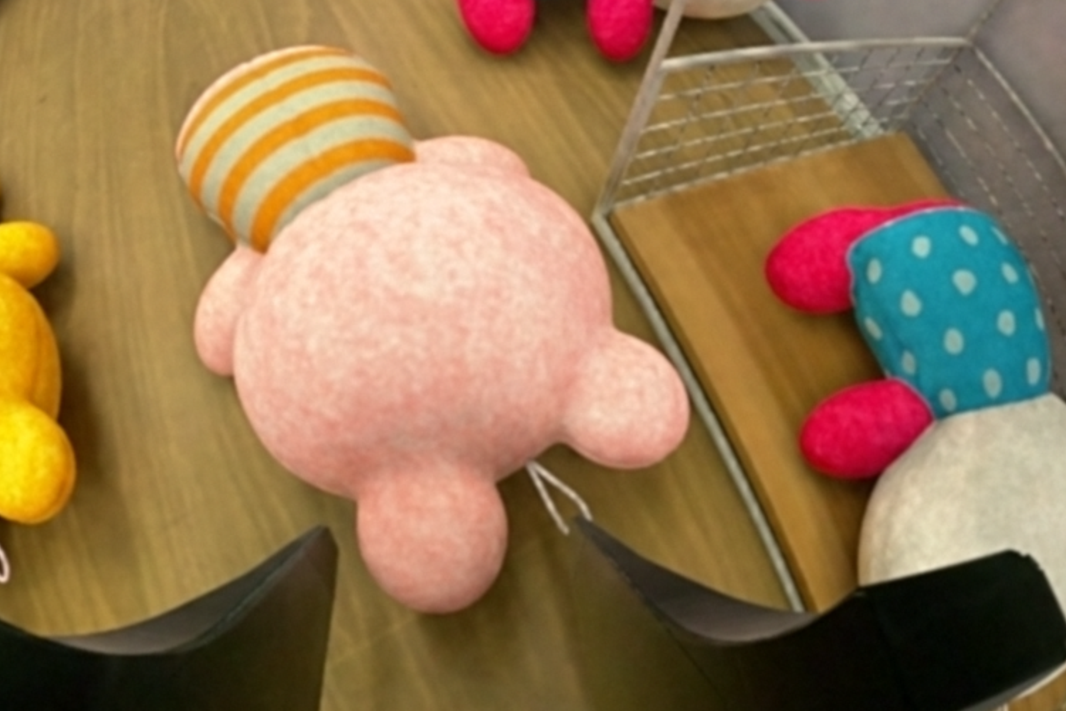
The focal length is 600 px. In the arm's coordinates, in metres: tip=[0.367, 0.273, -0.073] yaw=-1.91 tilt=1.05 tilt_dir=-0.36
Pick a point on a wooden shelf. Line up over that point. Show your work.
Wooden shelf: pixel (761, 369)
Spot straight below the gripper: (447, 525)
Offset right in the image: about 0.110 m
Offset up in the image: about 0.047 m
Image right, in the arm's axes = (cos(yaw), sin(yaw)) = (cos(-1.91), sin(-1.91)) = (-0.333, -0.943)
Image up, in the arm's axes = (-sin(yaw), cos(yaw)) = (0.943, -0.333)
Move = offset right * image right + offset up * image up = 0.110 * (-0.333, -0.943) + 0.047 * (0.943, -0.333) = (0.008, -0.119) m
New position = tip + move = (0.367, 0.273) + (0.008, -0.119) = (0.375, 0.154) m
Length of the move = sqrt(0.008^2 + (-0.119)^2) = 0.119 m
Lined up already (within 0.02 m)? 0.119 >= 0.02, so no
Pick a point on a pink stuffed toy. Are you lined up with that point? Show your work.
Pink stuffed toy: pixel (337, 320)
Spot straight below the gripper: (447, 525)
Offset right in the image: about -0.022 m
Offset up in the image: about 0.042 m
Image right, in the arm's axes = (cos(yaw), sin(yaw)) = (cos(-1.91), sin(-1.91)) = (-0.333, -0.943)
Image up, in the arm's axes = (-sin(yaw), cos(yaw)) = (0.943, -0.333)
Move = offset right * image right + offset up * image up = -0.022 * (-0.333, -0.943) + 0.042 * (0.943, -0.333) = (0.047, 0.007) m
New position = tip + move = (0.367, 0.273) + (0.047, 0.007) = (0.414, 0.280) m
Length of the move = sqrt(0.047^2 + 0.007^2) = 0.048 m
Lined up (within 0.02 m)? 0.048 >= 0.02, so no
